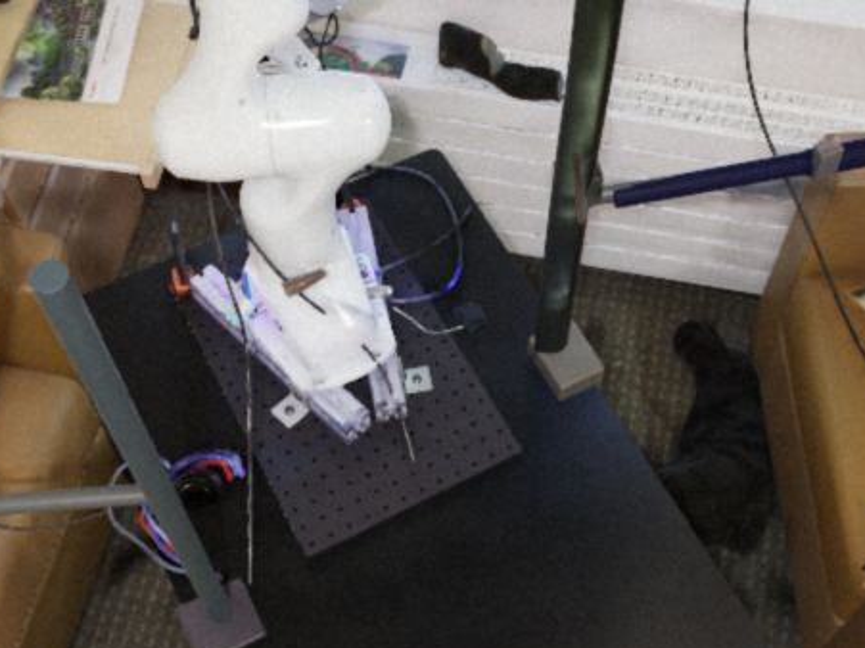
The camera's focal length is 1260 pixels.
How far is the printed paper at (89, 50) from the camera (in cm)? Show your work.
True span ≈ 18.1 cm
Edge pixels: (19, 47), (132, 52)
Span in the image = √((132 - 19)² + (52 - 47)²) = 113 px
Distance = focal length × true span / span in the image = 1260 × 18.1 / 113 = 201.8 cm
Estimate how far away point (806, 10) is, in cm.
196.6
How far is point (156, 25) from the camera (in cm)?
205.2
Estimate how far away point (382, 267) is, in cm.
175.9
